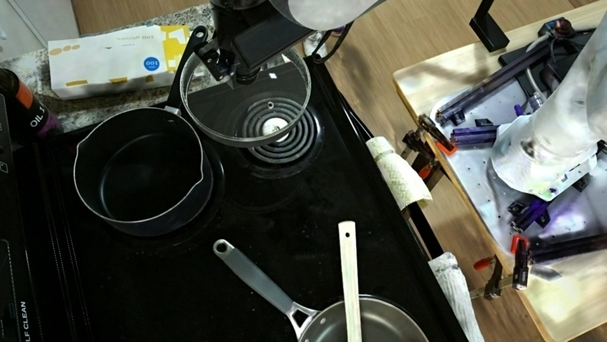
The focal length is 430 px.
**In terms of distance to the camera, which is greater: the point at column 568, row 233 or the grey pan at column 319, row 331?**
the point at column 568, row 233

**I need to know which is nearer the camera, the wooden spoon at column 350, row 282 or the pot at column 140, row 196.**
the wooden spoon

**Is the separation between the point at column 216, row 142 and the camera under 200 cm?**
yes

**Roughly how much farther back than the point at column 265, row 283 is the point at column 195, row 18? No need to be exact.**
around 38 cm

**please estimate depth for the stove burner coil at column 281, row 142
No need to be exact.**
around 82 cm

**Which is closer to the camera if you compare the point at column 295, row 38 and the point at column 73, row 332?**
the point at column 295, row 38

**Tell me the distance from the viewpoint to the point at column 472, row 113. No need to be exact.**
around 101 cm

